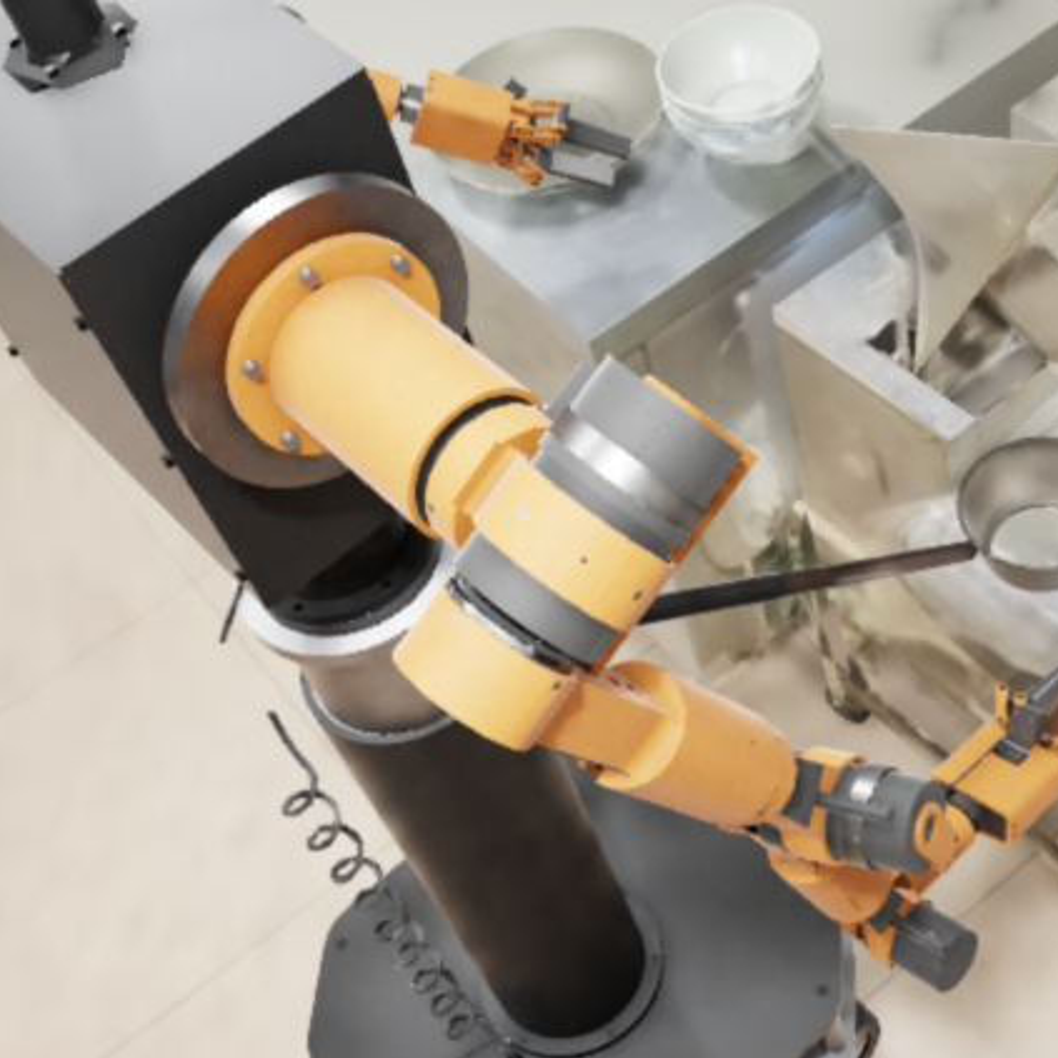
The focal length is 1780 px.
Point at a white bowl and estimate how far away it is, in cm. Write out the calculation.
Position in the image: (731, 61)
Edge pixels: (660, 84), (818, 45)
Span in the image = √((818 − 660)² + (84 − 45)²) = 163 px
True span ≈ 16.7 cm
Distance from the camera = focal length × true span ÷ span in the image = 1780 × 16.7 ÷ 163 = 182.4 cm
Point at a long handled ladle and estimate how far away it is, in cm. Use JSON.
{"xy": [1044, 483], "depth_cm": 170.7}
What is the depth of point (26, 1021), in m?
2.306
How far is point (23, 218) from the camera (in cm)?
82.5
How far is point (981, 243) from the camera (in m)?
1.485
